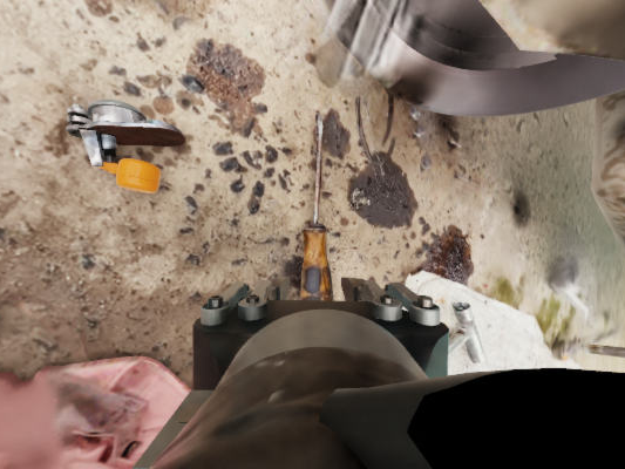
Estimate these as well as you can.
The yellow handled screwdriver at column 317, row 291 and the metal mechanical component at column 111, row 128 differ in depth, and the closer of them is the metal mechanical component.
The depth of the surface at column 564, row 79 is 0.22 m.
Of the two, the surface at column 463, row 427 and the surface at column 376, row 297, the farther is the surface at column 376, row 297.
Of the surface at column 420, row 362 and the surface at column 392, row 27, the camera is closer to the surface at column 420, row 362.
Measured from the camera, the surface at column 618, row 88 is 0.21 m away.
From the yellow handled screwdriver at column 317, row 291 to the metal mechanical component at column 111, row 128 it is 0.21 m.
